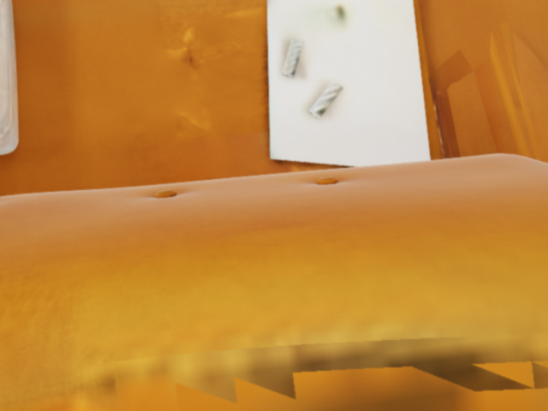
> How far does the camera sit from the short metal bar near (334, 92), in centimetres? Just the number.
89.0
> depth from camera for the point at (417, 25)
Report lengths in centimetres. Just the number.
94.2
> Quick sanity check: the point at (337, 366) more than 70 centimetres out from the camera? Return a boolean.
false
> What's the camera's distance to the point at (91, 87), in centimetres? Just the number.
89.3
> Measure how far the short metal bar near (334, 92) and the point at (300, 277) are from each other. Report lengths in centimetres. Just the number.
54.9
